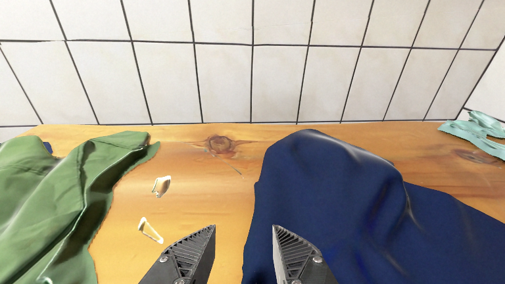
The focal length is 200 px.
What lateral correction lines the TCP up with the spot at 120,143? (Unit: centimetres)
left by 26.7 centimetres
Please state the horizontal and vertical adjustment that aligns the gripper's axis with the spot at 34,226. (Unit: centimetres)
left by 24.1 centimetres; down by 2.0 centimetres
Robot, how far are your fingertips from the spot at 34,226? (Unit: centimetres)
25.1 centimetres
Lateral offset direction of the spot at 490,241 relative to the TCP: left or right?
right
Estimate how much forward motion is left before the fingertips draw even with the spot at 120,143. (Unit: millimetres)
251 millimetres
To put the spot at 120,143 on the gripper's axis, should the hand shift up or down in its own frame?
up
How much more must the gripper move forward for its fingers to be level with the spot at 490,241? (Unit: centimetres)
9.9 centimetres
